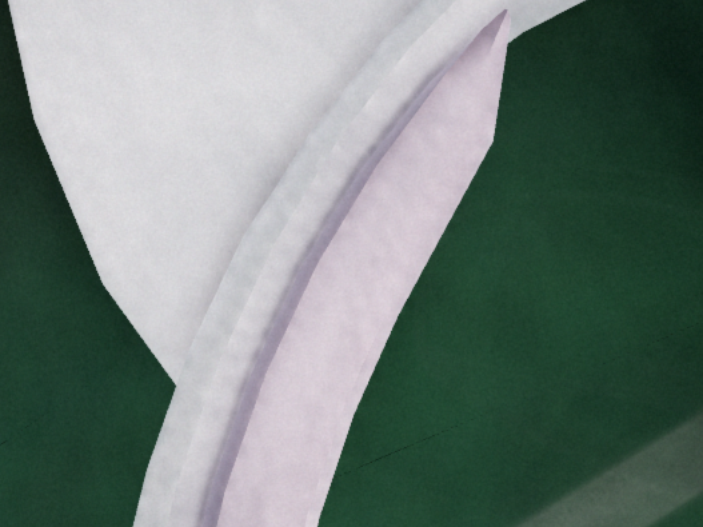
Prompt: Who's closer to the camera, the spot at pixel [352, 435] or the white pink cat ear headphones at [226, 80]? Tell me briefly.
Response: The white pink cat ear headphones at [226, 80] is closer.

Prompt: distance camera the spot at pixel [212, 182]
Tell me briefly.
Response: Close to 11.6 cm.

Prompt: I'm checking: the spot at pixel [255, 192] further than 20 cm from the camera?
Response: no

Prompt: What's the depth of the spot at pixel [451, 503] in this frame? Tell me briefly.
Response: About 17.1 cm.

Prompt: Distance between the spot at pixel [255, 192] and the white pink cat ear headphones at [226, 80] please
Tell me briefly.
Response: That's roughly 1.0 cm.

